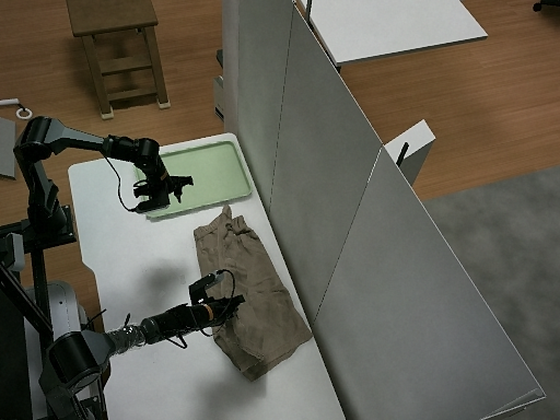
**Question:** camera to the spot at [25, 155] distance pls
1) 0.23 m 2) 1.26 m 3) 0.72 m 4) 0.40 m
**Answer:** 2

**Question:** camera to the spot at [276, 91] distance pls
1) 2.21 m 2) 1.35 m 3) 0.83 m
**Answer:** 2

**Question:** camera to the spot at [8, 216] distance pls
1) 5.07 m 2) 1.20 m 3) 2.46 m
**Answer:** 3

